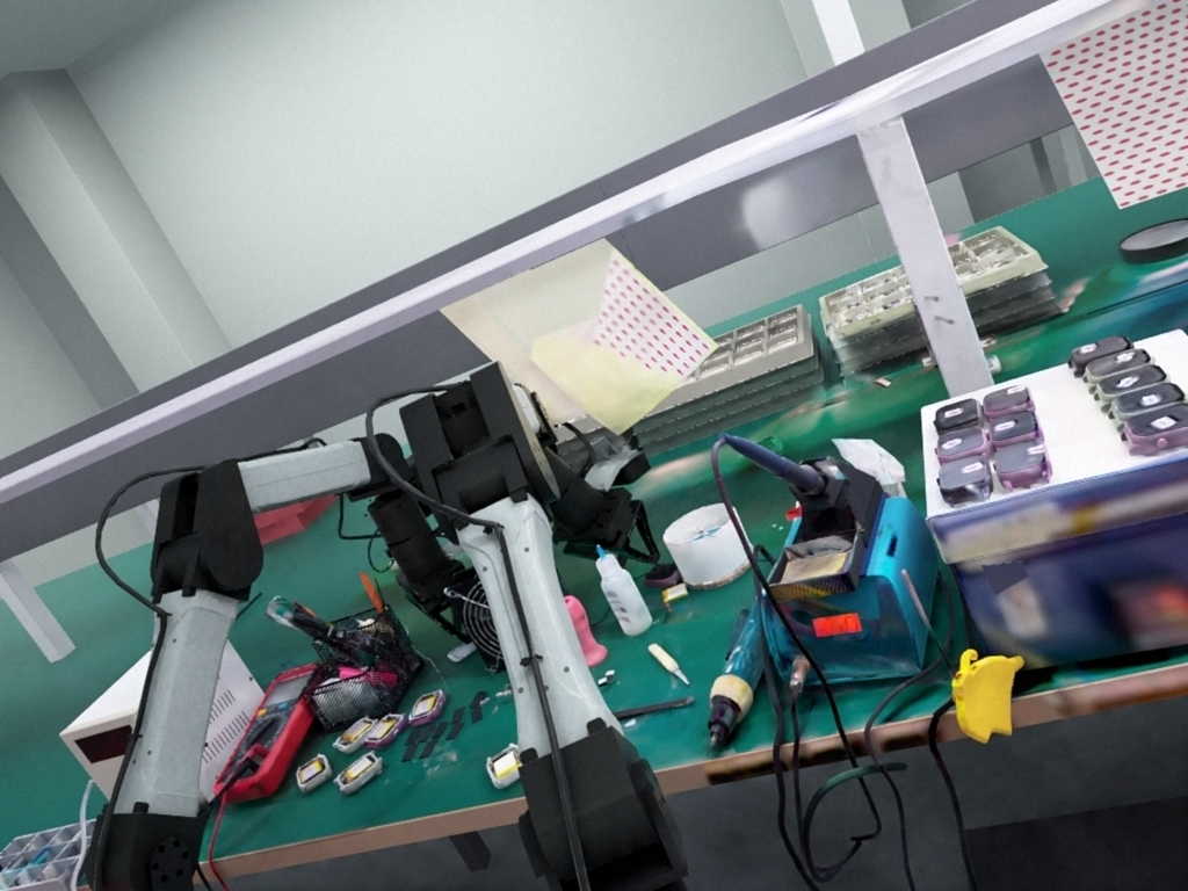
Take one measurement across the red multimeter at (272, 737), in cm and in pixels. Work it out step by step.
True size ~ 18.3 cm
Edges: (236, 802), (315, 663)
Size in the image = sqrt((315 - 236)**2 + (802 - 663)**2) = 160 px
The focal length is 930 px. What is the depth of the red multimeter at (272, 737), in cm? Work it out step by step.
Distance = focal length * true size / size in the image = 930 * 18.3 / 160 = 106.4 cm
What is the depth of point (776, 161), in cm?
85.5
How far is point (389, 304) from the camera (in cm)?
115.1
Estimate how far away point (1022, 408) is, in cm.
74.9
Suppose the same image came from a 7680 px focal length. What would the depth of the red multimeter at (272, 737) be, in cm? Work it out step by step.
Distance = focal length * true size / size in the image = 7680 * 18.3 / 160 = 878.4 cm
